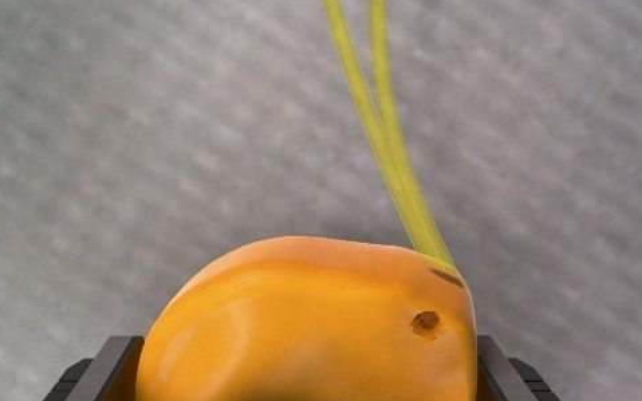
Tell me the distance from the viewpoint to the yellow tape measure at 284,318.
12.1 centimetres

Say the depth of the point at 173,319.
12.6 centimetres

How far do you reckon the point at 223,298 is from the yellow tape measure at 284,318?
1.2 centimetres

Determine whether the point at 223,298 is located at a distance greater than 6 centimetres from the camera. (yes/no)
yes

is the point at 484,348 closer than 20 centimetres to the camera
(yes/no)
yes

